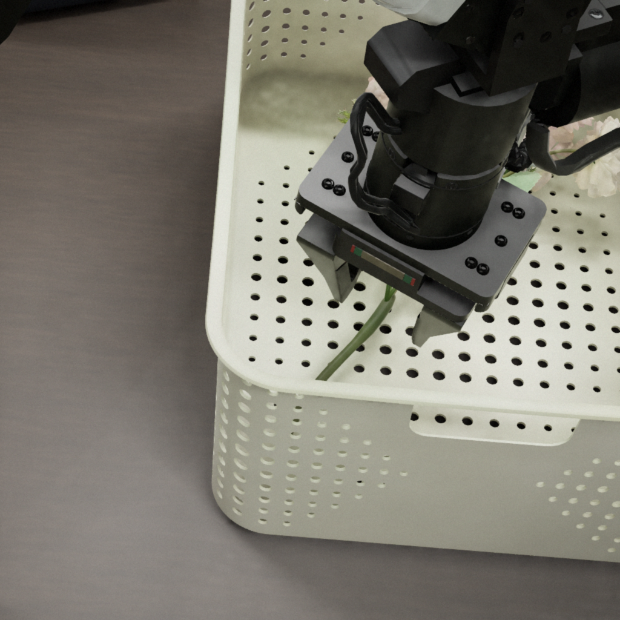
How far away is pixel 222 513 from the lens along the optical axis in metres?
0.873

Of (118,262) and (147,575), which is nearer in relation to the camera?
(147,575)

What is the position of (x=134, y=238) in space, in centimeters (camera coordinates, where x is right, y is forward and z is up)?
(-9.7, 98.1, 4.0)

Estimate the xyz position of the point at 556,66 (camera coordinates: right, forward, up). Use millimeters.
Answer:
(97, 696, 96)

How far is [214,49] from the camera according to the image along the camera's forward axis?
1088mm

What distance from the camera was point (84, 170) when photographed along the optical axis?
39.77 inches

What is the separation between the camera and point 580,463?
794mm

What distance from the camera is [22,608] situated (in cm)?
82.6

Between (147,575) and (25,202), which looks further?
(25,202)

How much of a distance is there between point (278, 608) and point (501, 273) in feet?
0.636

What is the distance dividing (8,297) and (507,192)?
285 mm

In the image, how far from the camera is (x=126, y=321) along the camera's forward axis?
0.943m

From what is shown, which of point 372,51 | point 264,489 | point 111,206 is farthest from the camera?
point 111,206

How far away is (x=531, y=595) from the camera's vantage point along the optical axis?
863 millimetres

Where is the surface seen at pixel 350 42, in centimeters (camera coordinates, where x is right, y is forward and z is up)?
(2.4, 105.4, 16.0)

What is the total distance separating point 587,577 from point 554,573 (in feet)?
0.054

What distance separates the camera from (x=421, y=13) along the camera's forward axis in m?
0.644

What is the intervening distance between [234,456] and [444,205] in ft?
0.503

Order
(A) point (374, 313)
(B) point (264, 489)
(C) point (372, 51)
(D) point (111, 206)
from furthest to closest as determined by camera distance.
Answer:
1. (D) point (111, 206)
2. (A) point (374, 313)
3. (B) point (264, 489)
4. (C) point (372, 51)

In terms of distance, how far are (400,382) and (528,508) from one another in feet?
0.418

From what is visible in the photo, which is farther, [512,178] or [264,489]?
[512,178]

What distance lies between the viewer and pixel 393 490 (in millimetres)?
818

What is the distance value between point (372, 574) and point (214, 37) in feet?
1.280
